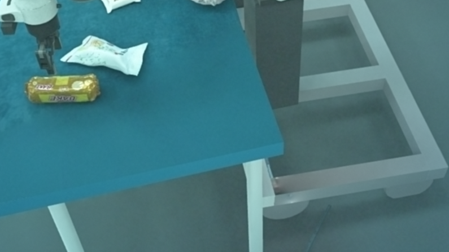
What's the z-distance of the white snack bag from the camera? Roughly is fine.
6 feet
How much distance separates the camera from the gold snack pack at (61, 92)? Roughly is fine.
6 feet
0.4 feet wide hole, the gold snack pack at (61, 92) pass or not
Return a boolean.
true
